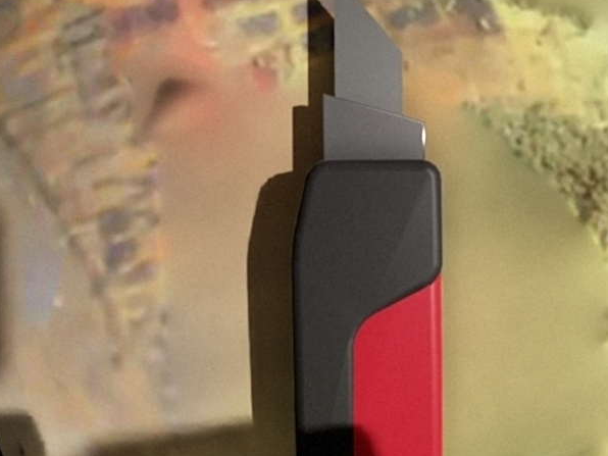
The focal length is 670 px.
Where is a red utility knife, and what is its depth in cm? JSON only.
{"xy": [350, 374], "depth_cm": 13.7}
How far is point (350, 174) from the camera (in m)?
0.128
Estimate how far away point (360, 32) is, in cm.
13.0
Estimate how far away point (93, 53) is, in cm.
14.1
